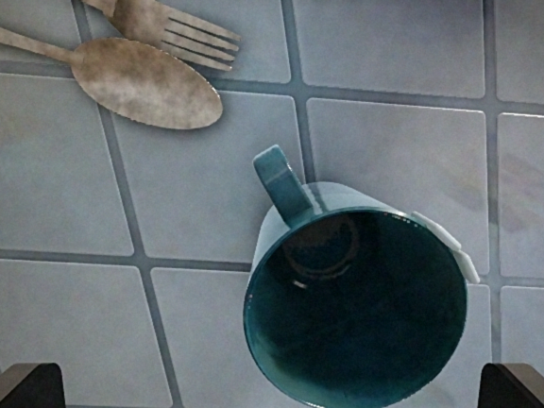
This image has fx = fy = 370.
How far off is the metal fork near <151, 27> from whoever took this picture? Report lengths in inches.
~7.8 inches

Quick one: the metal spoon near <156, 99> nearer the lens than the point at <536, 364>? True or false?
true

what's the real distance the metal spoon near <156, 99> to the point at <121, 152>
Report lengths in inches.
~1.5 inches

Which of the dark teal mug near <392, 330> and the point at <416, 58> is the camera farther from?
the point at <416, 58>

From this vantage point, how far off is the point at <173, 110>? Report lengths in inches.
~7.9 inches

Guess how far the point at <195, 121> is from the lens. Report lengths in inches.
~7.8 inches

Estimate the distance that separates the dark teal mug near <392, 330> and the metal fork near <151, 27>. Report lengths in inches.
~7.8 inches

